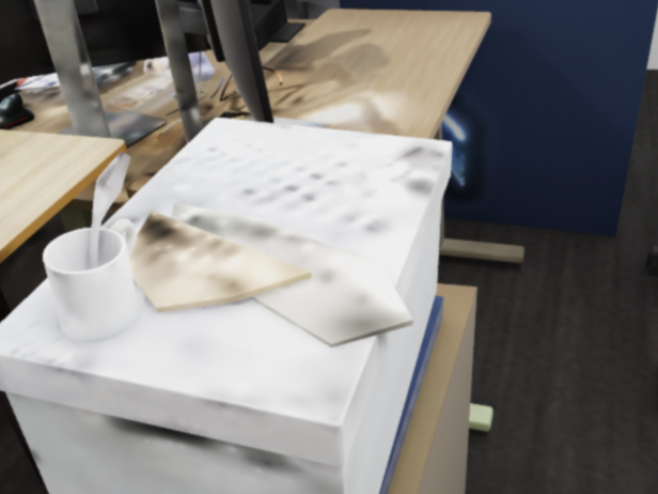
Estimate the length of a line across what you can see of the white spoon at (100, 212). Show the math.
True span ~ 9.0 cm
Edge pixels: (89, 253), (117, 155)
Span in pixels = sqrt((117 - 89)**2 + (253 - 155)**2) = 102 px
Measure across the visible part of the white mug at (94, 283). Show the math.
True span ~ 6.7 cm
Edge pixels: (52, 294), (132, 275)
Span in pixels = sqrt((132 - 52)**2 + (294 - 275)**2) = 82 px
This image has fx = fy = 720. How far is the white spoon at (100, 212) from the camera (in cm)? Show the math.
Distance from the camera = focal length * true span / span in pixels = 720 * 9.0 / 102 = 63.5 cm
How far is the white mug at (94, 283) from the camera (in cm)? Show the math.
Distance from the camera = focal length * true span / span in pixels = 720 * 6.7 / 82 = 58.8 cm
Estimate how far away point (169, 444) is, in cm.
63.4
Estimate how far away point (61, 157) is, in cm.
122.3
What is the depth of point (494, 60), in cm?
214.1
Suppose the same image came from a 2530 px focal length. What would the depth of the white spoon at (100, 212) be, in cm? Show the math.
Distance from the camera = focal length * true span / span in pixels = 2530 * 9.0 / 102 = 223.2 cm
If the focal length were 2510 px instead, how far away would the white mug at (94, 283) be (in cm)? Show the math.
Distance from the camera = focal length * true span / span in pixels = 2510 * 6.7 / 82 = 205.1 cm
